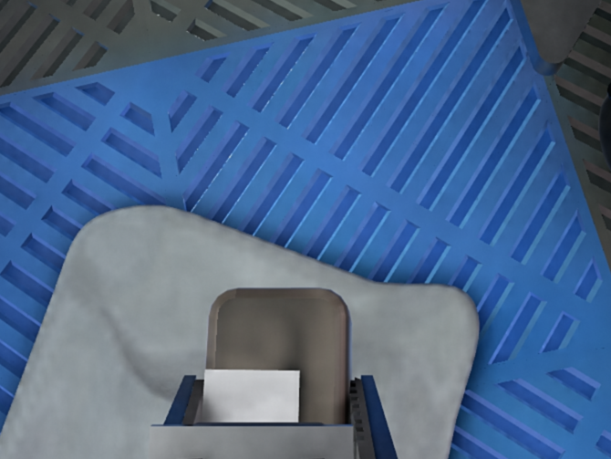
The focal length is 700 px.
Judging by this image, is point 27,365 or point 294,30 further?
point 294,30

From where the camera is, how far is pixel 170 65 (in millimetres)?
380

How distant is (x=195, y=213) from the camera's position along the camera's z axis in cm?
35.6

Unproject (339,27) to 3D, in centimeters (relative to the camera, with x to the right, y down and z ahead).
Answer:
(1.8, -10.9, 38.0)

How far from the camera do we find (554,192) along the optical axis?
0.35 meters

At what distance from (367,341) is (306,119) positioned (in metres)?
0.12

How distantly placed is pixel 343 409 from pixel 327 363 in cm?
1.3

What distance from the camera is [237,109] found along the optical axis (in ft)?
1.21

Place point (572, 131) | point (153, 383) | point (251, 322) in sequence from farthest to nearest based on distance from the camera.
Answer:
1. point (572, 131)
2. point (153, 383)
3. point (251, 322)

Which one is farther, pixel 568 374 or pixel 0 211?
pixel 0 211

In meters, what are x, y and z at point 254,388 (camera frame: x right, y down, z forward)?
(-0.014, 0.045, 0.201)

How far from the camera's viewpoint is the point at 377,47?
1.244 ft

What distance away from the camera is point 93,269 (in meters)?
0.34

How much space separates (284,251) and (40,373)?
126 millimetres

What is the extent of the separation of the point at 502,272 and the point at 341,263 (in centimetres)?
7.8

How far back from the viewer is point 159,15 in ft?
1.27

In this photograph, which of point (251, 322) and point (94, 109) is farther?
point (94, 109)

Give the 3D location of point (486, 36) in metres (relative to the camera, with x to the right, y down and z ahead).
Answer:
(0.097, -0.103, 0.376)

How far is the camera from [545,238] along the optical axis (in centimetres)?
34.1

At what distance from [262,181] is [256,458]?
27.2 cm

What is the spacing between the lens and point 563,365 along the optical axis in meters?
0.33

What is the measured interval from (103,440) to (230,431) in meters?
0.24

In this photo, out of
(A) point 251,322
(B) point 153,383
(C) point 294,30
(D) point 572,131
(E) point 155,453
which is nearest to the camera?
(E) point 155,453
